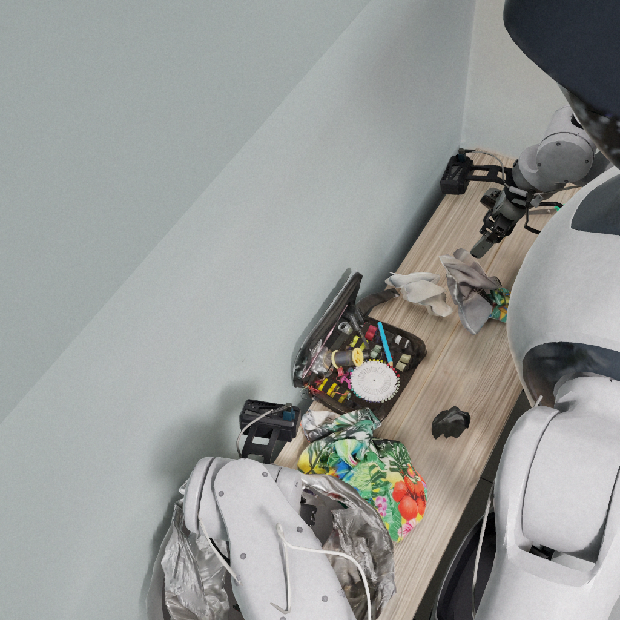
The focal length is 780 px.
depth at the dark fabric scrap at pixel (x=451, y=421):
1.2 metres
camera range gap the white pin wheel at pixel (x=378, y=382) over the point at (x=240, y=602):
0.6 metres
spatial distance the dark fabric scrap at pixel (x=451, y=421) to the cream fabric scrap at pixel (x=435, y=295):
0.3 metres
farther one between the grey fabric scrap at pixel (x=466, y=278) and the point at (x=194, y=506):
the grey fabric scrap at pixel (x=466, y=278)
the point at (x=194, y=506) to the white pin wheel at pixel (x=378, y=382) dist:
0.6 metres
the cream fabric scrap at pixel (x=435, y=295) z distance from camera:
1.4 metres
